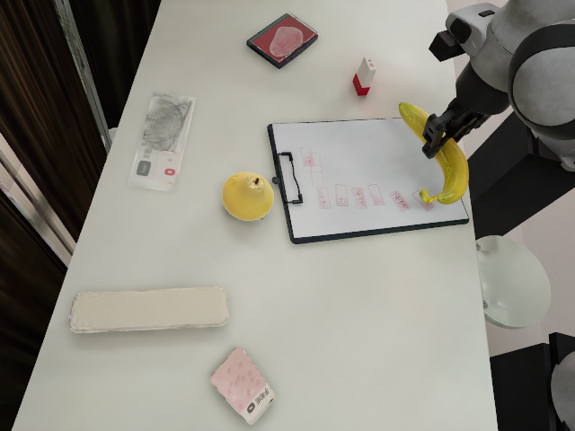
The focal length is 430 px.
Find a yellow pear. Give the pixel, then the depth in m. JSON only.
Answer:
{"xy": [251, 191], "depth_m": 0.588}

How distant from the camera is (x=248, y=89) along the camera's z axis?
775 millimetres

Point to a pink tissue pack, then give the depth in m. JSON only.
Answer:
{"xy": [237, 365], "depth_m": 0.537}

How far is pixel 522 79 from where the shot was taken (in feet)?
1.235

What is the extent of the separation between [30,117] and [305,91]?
0.474m

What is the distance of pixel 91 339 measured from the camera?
21.57 inches

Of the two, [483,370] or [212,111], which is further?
[212,111]

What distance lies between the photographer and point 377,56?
2.852 ft

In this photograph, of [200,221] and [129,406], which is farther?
[200,221]

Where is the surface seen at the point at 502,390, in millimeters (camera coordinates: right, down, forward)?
(355, 288, 714)

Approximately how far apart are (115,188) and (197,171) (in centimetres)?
12.3

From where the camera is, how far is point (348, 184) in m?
0.711

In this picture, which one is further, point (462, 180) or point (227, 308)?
point (462, 180)

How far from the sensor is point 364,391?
0.574m

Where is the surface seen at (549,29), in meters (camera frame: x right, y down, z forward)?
(0.218, -0.155, 0.360)

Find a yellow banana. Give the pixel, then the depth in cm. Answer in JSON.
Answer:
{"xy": [451, 168], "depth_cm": 63.7}

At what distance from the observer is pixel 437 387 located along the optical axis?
0.592 m

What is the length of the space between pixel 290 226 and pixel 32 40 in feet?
1.823

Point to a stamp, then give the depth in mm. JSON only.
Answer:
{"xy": [360, 78], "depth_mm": 794}

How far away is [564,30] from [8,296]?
0.754 m

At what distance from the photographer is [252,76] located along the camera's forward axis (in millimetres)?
790
